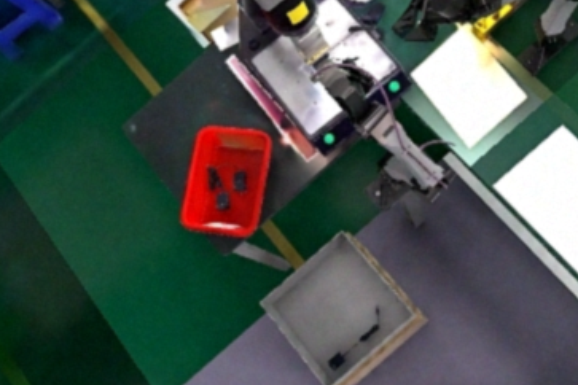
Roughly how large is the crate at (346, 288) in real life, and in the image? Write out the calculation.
Physical span ≈ 38.9 cm
Opposite edges: (299, 268), (373, 354)
Span in pixels = sqrt((373 - 299)^2 + (354 - 268)^2) = 113 px
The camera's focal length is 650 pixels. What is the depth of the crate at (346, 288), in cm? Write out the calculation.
Distance from the camera = focal length * physical span / span in pixels = 650 * 38.9 / 113 = 223.8 cm
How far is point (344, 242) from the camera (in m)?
2.344
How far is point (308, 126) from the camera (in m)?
2.053
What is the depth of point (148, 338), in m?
2.900
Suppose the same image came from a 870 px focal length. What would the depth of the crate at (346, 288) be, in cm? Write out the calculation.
Distance from the camera = focal length * physical span / span in pixels = 870 * 38.9 / 113 = 299.5 cm
